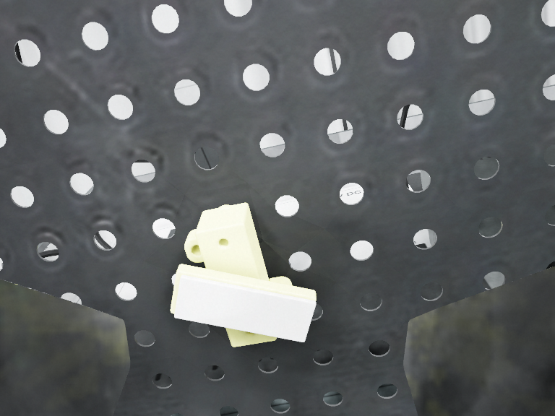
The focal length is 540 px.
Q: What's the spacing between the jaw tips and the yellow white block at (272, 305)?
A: Around 0.6 inches, I'd say.
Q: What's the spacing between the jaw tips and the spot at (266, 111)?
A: Around 2.0 inches, I'd say.
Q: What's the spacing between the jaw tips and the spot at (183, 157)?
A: Around 1.9 inches, I'd say.
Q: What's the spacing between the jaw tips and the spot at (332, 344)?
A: Around 1.9 inches, I'd say.
